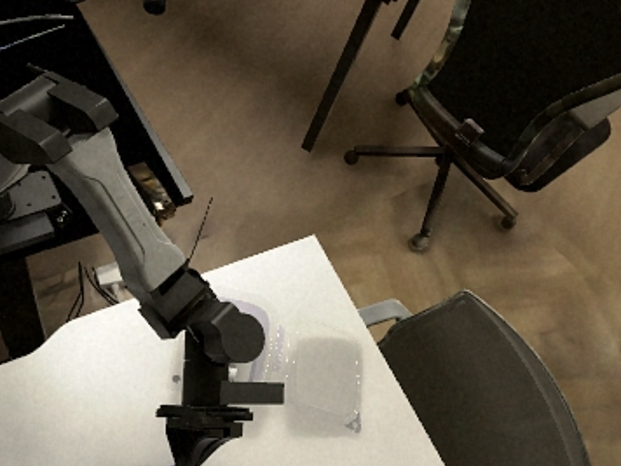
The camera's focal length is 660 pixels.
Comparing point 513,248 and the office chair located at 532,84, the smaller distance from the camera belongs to the office chair located at 532,84.
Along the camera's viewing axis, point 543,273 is 2.33 m out.
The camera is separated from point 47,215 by 1.08 m.
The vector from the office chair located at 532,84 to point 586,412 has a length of 1.07 m.
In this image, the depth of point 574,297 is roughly 2.32 m.
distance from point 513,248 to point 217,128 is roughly 1.11 m
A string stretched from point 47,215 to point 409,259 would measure 1.36 m.
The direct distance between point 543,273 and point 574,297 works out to 0.13 m.
